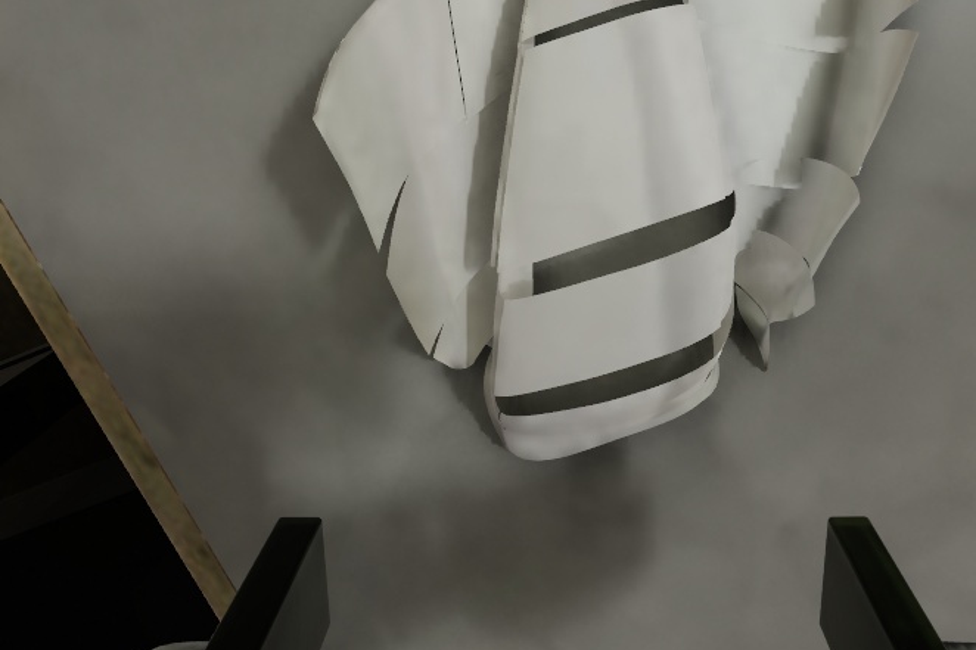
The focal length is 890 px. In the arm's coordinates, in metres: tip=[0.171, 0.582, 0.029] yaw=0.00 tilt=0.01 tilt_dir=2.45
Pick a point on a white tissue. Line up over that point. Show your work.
White tissue: at (804, 120)
Where the gripper would land: (575, 423)
Gap right in the image ~ 0.055 m
Gap up in the image ~ 0.068 m
Image right, in the arm's axes = (cos(yaw), sin(yaw)) = (cos(0.00), sin(0.00)) = (1.000, 0.000)
Image up, in the arm's axes = (-sin(yaw), cos(yaw)) = (0.000, 1.000)
Move = gap right * image right + gap up * image up = 0.055 * (1.000, 0.000) + 0.068 * (0.000, 1.000) = (0.055, 0.068) m
Goal = tip + move = (0.171, 0.582) + (0.055, 0.068) = (0.226, 0.650) m
Length of the move = sqrt(0.055**2 + 0.068**2) = 0.087 m
Lined up before the move (within 0.02 m)? 0.087 >= 0.02, so no
